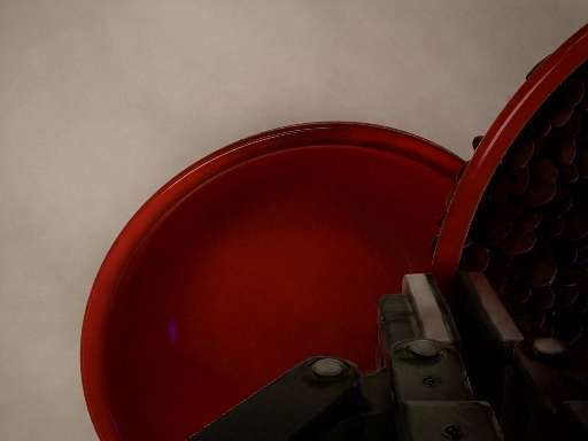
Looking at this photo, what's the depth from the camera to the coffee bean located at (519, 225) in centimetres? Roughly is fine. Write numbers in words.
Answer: Nineteen centimetres
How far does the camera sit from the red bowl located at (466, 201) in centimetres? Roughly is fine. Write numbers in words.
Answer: Fifteen centimetres
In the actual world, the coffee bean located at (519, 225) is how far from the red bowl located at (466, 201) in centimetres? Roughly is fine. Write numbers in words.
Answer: Four centimetres
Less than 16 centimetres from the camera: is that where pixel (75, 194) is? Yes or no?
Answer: No
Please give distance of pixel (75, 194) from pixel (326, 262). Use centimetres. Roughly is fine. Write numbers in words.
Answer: Ten centimetres
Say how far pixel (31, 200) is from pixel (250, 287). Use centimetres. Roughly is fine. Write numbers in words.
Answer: Nine centimetres
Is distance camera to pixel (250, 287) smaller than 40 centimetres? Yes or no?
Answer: Yes
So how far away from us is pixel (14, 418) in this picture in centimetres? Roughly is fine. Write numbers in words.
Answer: Twenty-nine centimetres
